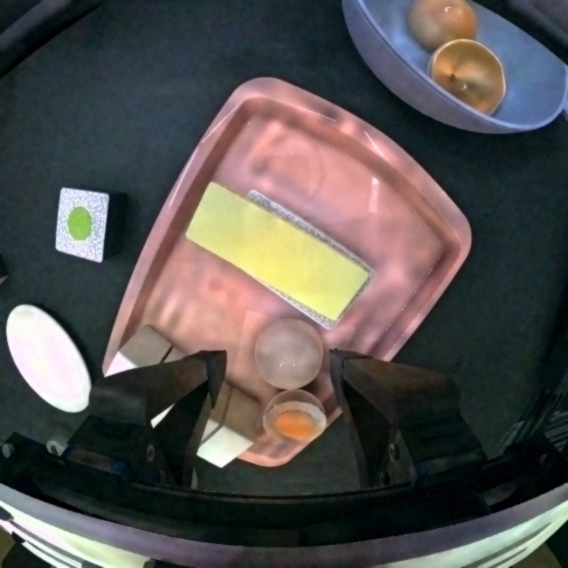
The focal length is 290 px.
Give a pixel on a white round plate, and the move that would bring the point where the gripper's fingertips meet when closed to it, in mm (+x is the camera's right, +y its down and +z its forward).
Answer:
[41,334], offset (-189, 4, 27)

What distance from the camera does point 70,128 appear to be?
5.03 inches

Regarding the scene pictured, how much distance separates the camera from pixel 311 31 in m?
0.113

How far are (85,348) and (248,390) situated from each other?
0.125m

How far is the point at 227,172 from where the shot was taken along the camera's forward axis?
0.137 metres

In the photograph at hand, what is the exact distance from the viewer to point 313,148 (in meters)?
0.133

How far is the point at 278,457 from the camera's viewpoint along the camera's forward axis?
185mm

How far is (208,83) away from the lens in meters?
0.124

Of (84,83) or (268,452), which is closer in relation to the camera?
(84,83)

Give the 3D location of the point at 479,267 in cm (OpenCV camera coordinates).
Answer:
(12.2, -1.0, 15.1)

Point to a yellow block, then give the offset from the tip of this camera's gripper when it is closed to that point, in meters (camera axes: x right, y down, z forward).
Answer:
(294, 272), offset (0.008, -0.040, -0.026)

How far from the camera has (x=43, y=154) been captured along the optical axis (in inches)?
5.19

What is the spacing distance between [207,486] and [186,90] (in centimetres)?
30.9

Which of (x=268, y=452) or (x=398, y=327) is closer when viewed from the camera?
(x=398, y=327)

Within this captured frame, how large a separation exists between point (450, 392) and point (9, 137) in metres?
0.294

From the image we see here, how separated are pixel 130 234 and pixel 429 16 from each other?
20.5 centimetres

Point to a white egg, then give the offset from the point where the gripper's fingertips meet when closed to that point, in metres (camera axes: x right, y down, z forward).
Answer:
[289,354], offset (0.006, -0.001, -0.004)

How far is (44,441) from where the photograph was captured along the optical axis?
6.85 inches

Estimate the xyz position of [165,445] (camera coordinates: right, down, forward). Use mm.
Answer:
(-43, 59, 87)
